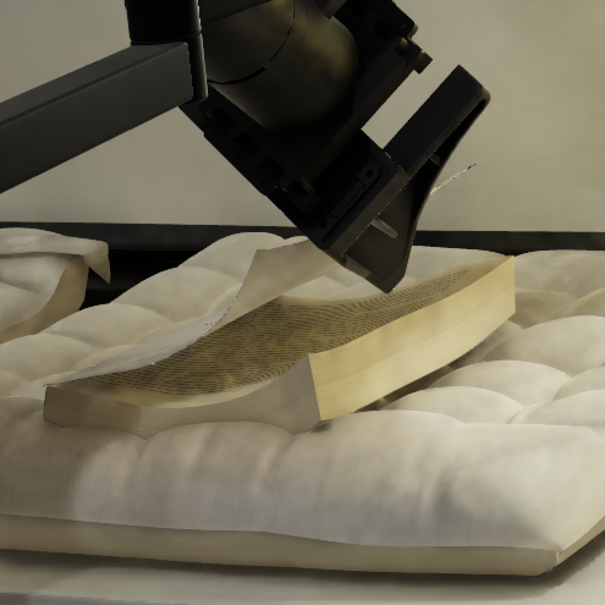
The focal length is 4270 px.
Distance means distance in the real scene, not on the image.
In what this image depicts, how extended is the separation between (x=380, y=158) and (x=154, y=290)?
372mm

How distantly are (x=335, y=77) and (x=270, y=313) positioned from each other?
9.49 inches

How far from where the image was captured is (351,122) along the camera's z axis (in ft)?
6.094

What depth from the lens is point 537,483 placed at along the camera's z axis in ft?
5.950

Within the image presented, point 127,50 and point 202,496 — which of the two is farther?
point 202,496

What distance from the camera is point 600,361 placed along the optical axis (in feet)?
6.544

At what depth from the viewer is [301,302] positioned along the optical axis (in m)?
2.087

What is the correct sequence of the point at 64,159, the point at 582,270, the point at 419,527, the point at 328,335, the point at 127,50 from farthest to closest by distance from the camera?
the point at 582,270 → the point at 328,335 → the point at 419,527 → the point at 127,50 → the point at 64,159

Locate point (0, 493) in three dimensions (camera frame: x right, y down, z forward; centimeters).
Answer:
(-13.6, 8.6, 192.8)

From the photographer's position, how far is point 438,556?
5.985 feet

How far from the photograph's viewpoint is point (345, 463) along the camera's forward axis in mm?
1844

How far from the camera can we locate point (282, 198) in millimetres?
1872

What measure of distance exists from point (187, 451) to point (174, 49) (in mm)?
499

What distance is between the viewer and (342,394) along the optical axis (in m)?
1.879

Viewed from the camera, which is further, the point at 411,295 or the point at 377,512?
the point at 411,295

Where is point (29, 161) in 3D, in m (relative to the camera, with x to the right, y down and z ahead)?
(-0.082, -0.042, 1.292)

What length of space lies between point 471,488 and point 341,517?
0.196 ft

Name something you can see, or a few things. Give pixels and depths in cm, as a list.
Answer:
- open book (284, 339): 199.7 cm
